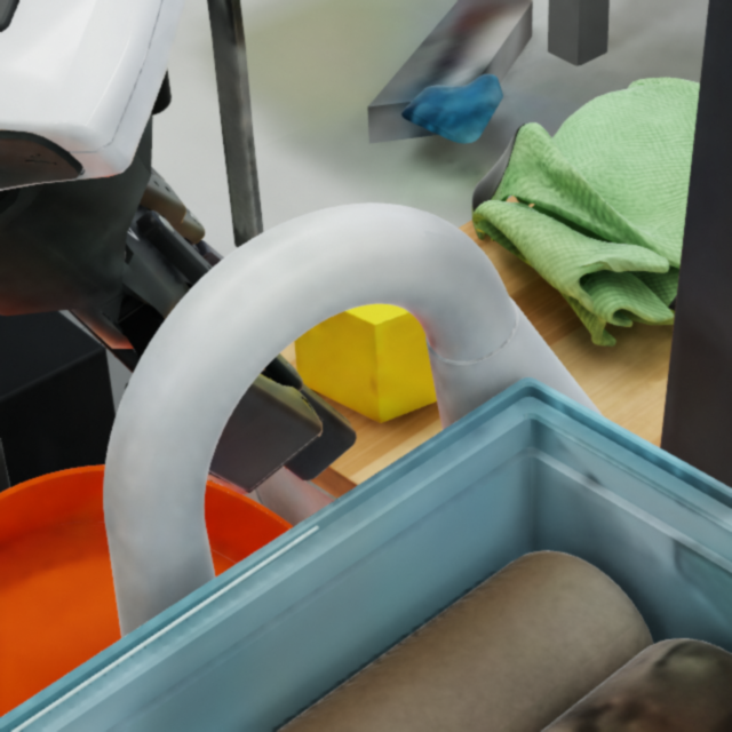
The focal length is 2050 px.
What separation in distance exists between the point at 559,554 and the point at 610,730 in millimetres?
49

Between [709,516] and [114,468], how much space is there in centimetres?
11.4

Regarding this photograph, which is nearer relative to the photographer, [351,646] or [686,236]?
[351,646]

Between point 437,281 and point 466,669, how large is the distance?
7.5cm

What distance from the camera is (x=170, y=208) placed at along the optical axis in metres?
0.58

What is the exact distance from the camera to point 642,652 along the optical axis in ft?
1.32

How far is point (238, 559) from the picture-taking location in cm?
69.9

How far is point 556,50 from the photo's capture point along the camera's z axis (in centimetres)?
205.0

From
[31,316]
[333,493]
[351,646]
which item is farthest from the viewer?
[31,316]

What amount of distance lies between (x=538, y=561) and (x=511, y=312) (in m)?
0.05

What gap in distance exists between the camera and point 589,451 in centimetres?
41.2

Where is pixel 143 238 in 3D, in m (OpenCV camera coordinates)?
(-0.059, -0.034, 0.542)

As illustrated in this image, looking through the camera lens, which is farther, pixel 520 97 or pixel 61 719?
pixel 520 97

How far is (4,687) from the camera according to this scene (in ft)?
2.10

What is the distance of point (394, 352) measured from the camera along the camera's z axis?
675mm

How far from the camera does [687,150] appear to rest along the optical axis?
74.5 cm

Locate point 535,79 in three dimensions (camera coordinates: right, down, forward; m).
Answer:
(0.167, -0.282, 2.019)
